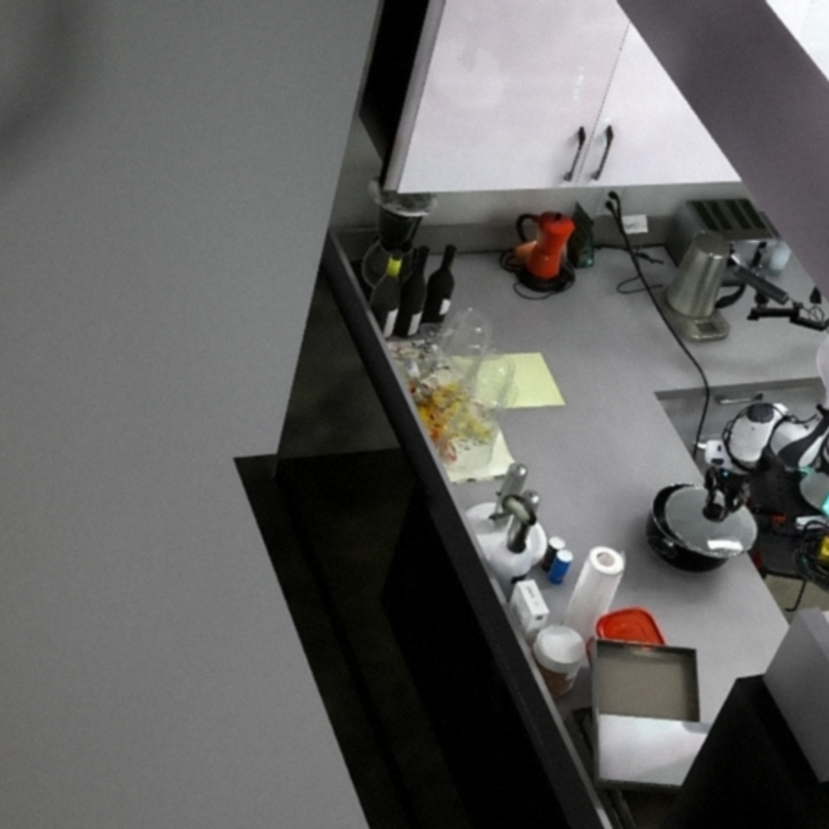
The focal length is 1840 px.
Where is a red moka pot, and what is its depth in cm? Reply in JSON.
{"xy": [555, 225], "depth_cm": 528.4}
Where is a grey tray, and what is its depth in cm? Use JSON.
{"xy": [671, 671], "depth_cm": 420.5}
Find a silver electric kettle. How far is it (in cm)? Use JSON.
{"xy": [699, 277], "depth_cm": 537.6}
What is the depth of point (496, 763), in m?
4.788
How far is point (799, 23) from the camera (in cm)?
486.1
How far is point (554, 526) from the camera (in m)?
4.716
